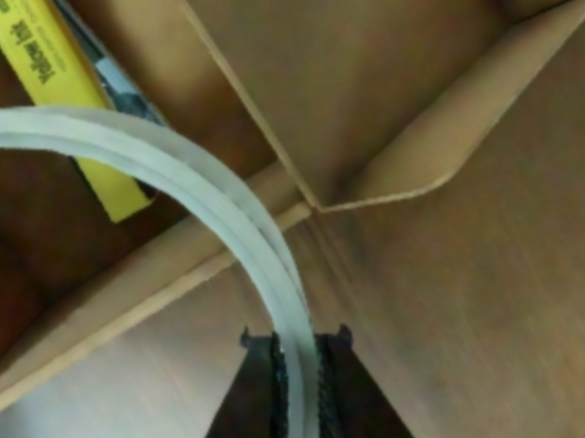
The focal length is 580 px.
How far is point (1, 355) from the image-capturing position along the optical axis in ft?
0.711

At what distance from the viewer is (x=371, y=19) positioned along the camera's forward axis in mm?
181

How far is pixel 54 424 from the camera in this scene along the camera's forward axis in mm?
279

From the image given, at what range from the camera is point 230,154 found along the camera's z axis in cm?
24.8

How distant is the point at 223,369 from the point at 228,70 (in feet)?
0.550

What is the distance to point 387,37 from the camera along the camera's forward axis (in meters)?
0.184

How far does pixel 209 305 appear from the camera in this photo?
0.267m

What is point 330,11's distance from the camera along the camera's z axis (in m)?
0.171

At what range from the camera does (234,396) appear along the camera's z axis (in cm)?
7.1

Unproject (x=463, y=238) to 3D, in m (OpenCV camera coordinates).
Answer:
(0.075, 0.007, 0.263)

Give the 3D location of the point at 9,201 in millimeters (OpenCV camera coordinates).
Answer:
(-124, -8, 250)

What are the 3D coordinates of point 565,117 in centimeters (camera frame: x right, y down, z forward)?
(11.6, -4.4, 25.1)

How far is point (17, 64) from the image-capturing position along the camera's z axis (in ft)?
0.695
